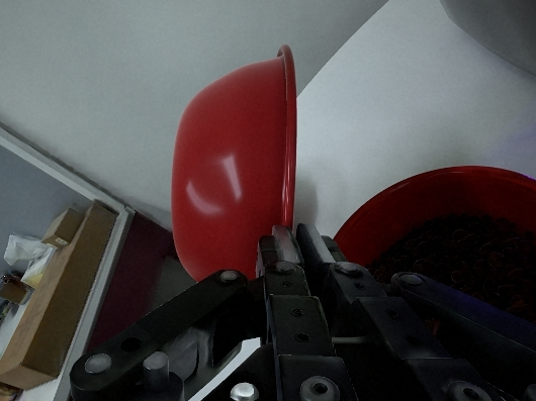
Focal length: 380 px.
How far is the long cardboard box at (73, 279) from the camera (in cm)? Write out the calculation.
Real size ≈ 46.0 cm
Edges: (19, 387), (108, 210)
Apparent size = sqrt((108 - 19)^2 + (387 - 210)^2) = 198 px
Depth = focal length * real size / apparent size = 380 * 46.0 / 198 = 88.3 cm
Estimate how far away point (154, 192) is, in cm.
107.0
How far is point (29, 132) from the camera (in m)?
0.962
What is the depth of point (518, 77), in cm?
33.6
